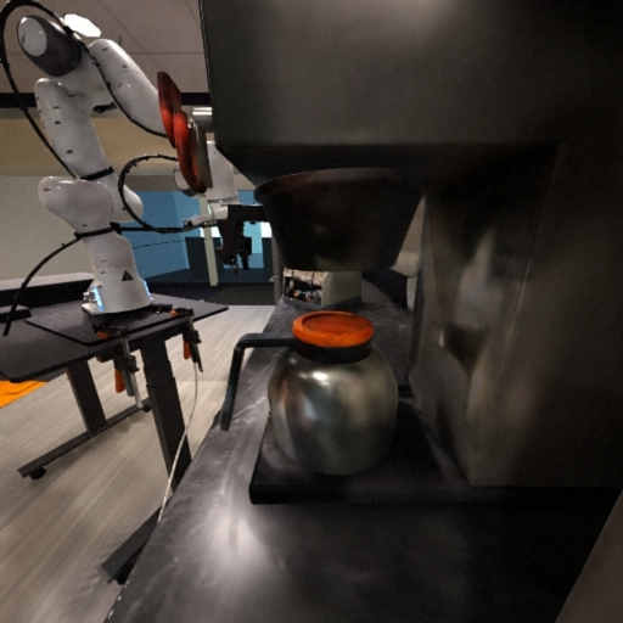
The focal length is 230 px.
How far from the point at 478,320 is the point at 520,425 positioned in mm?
109

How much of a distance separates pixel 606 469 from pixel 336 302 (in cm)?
74.5

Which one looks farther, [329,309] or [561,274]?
[329,309]

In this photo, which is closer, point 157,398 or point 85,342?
point 85,342

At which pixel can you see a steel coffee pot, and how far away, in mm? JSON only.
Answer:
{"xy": [320, 415], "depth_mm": 236}

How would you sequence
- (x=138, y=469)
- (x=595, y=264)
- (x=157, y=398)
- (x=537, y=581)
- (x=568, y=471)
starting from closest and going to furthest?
(x=595, y=264)
(x=537, y=581)
(x=568, y=471)
(x=157, y=398)
(x=138, y=469)

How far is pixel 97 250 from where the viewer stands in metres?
0.700

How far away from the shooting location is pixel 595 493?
0.828 ft

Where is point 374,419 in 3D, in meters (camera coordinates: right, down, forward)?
(0.066, 0.113, 0.245)

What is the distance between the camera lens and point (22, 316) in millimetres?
839

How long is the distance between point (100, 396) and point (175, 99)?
2.306m

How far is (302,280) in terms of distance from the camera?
37.67 inches

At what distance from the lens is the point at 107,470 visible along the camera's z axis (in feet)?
3.881

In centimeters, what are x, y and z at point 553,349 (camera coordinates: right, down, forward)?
(21.2, 3.4, 20.4)

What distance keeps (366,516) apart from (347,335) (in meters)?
0.195

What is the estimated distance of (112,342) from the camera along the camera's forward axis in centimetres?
64.6

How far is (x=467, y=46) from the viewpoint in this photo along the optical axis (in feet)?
0.457

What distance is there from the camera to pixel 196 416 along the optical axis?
1535mm
